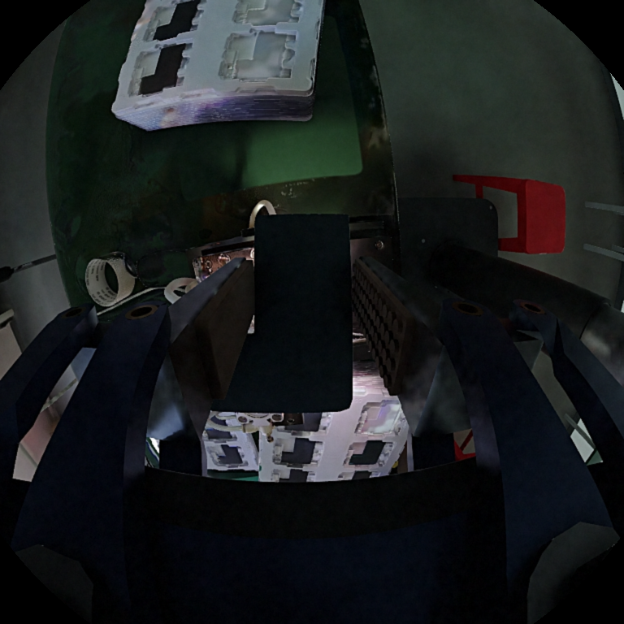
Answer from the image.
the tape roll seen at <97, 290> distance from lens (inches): 14.8
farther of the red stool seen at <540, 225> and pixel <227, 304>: red stool seen at <540, 225>
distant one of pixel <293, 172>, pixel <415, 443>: pixel <293, 172>
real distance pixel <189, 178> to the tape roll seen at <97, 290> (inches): 10.5
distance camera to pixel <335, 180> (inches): 14.5
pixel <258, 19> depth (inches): 7.4
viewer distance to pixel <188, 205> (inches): 14.6
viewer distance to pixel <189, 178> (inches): 13.9
